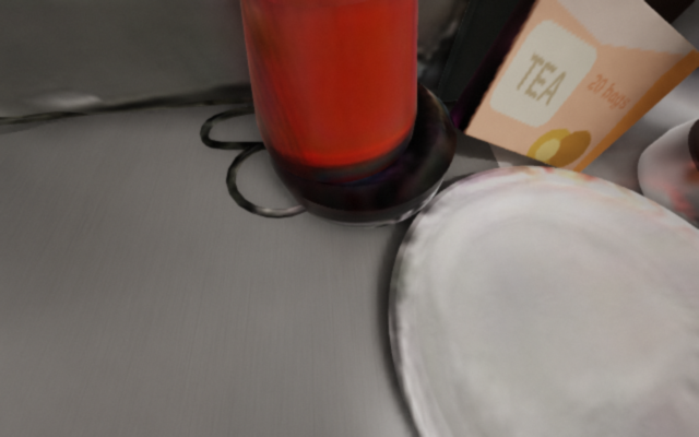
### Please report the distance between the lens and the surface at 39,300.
0.155 metres

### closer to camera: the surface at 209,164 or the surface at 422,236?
the surface at 422,236

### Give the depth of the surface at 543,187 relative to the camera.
0.167 metres

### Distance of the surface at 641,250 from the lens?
0.154 metres

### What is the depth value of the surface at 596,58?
0.138 metres

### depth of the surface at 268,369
0.135 metres

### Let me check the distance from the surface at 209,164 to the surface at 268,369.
0.185 metres

